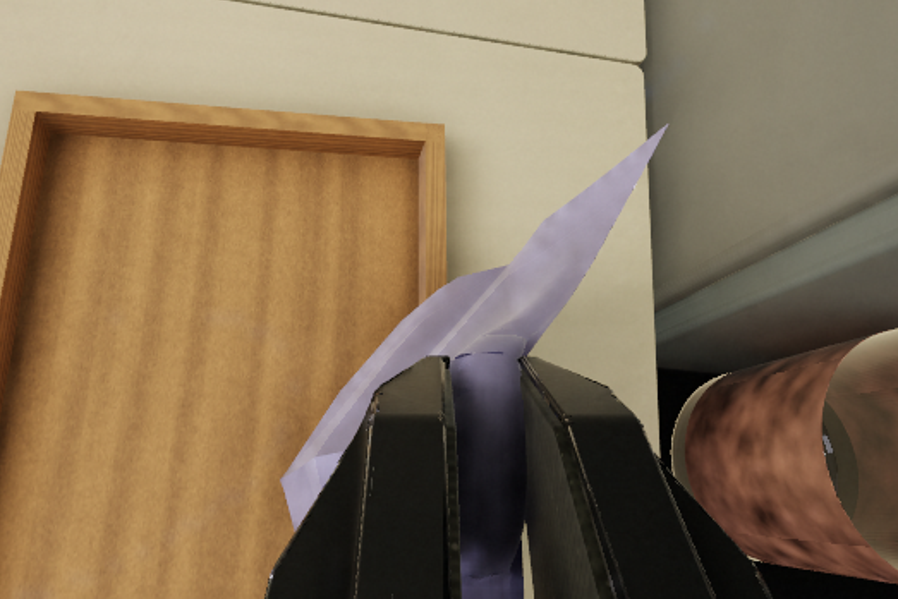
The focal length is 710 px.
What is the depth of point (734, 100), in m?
0.28
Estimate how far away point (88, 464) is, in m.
0.24
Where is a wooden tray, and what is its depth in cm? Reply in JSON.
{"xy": [109, 115], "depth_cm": 26.3}
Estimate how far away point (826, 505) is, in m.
0.23
